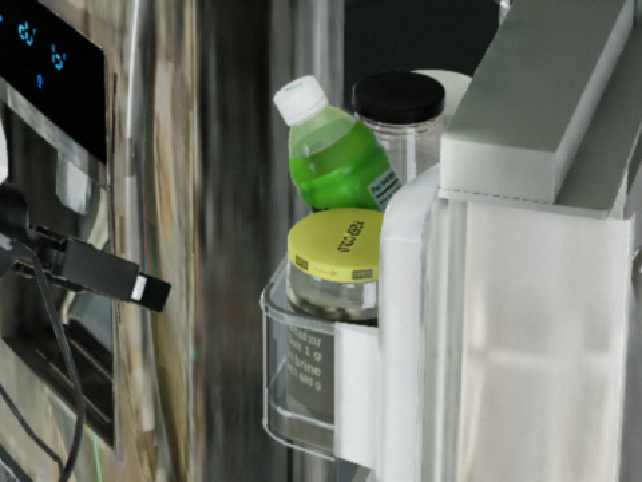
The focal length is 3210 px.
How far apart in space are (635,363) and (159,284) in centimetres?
34.1

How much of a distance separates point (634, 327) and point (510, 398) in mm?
112

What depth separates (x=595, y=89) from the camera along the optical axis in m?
1.997

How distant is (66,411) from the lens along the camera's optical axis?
3.093 m

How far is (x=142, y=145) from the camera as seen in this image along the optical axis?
8.907 ft

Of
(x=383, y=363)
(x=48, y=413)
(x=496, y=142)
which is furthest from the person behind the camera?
(x=48, y=413)

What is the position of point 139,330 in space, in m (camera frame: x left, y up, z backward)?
(0.158, -0.077, -2.795)

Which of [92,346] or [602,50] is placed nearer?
[602,50]

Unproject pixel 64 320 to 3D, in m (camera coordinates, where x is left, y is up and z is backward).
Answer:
(0.256, -0.080, -3.217)

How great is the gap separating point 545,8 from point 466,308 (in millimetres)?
224

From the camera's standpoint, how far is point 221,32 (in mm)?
2701

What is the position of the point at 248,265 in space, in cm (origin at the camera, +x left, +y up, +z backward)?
(6.4, -2.2, -282.4)

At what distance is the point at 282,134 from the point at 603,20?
777mm

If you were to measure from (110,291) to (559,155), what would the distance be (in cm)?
38.2

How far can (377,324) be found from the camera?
2.064 metres

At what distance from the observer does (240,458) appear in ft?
9.556

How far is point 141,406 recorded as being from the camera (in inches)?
111.56

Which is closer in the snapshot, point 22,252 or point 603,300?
point 603,300

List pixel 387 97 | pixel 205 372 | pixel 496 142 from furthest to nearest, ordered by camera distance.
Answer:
1. pixel 205 372
2. pixel 387 97
3. pixel 496 142

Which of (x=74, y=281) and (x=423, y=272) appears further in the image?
(x=74, y=281)

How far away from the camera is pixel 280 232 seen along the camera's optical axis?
2831 mm

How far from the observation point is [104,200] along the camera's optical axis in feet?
10.474

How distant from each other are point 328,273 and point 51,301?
0.581 feet
